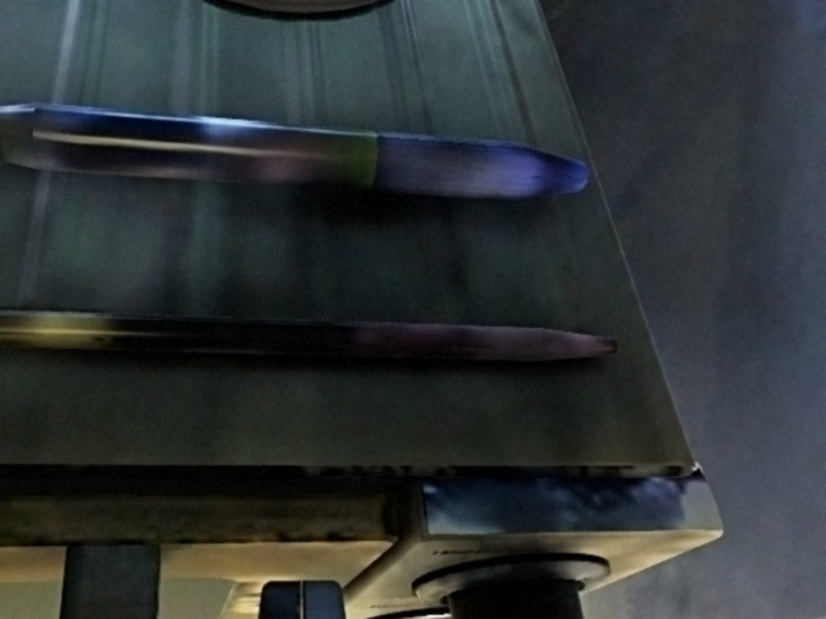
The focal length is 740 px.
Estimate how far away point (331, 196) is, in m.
0.17
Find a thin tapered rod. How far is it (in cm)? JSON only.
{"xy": [332, 338], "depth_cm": 14.7}
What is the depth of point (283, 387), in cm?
14.6
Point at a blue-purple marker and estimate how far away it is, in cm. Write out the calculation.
Pixel: (249, 146)
Edges: (198, 179), (203, 116)
Span in the image = √((203 − 198)² + (179 − 116)²) = 63 px
Physical span ≈ 1.4 cm
Depth = focal length × physical span ÷ span in the image = 740 × 1.4 ÷ 63 = 16.4 cm
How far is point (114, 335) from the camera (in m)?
0.14
